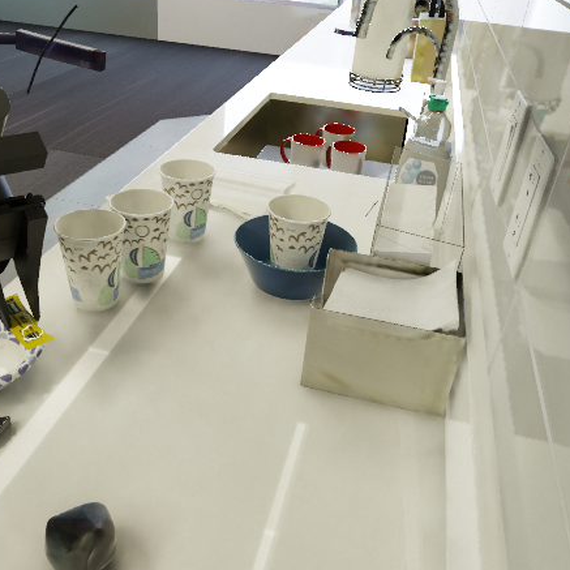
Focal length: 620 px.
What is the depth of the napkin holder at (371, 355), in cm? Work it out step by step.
Real size ≈ 16.0 cm
Opposite edges: (309, 313), (462, 347)
Size in the image = √((462 − 309)² + (347 − 313)²) = 157 px
Depth = focal length × real size ÷ size in the image = 620 × 16.0 ÷ 157 = 63.2 cm
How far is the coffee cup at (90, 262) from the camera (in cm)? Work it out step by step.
Real size ≈ 13.4 cm
Opposite edges: (90, 209), (90, 311)
Size in the image = 311 − 209 = 102 px
Depth = focal length × real size ÷ size in the image = 620 × 13.4 ÷ 102 = 81.5 cm
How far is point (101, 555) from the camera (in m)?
0.481
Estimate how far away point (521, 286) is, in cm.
52.8
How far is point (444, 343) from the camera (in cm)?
63.5
